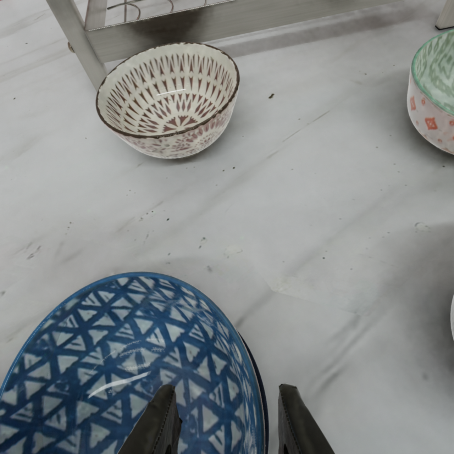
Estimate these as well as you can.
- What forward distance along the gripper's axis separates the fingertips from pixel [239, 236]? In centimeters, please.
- 14.2 cm from the fingertips.
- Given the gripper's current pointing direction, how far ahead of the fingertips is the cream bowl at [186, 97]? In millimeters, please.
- I'd say 245 mm.
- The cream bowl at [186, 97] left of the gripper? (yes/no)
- Yes.
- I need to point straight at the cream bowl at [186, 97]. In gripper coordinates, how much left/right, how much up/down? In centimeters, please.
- The gripper should go 4.0 cm to the left and 8.1 cm up.
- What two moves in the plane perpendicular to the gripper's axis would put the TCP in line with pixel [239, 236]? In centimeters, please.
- To center pixel [239, 236] on the tool axis, the gripper moves 0.8 cm to the right and 1.5 cm down.
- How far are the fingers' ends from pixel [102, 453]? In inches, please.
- My estimate: 3.8 in.
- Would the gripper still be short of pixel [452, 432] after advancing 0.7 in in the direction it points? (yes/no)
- Yes.
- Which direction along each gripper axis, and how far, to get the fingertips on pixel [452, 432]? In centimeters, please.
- The fingertips will meet pixel [452, 432] after a gripper-frame move of 11.9 cm to the right, 7.7 cm down and 3.5 cm forward.
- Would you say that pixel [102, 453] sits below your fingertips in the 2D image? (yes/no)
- Yes.
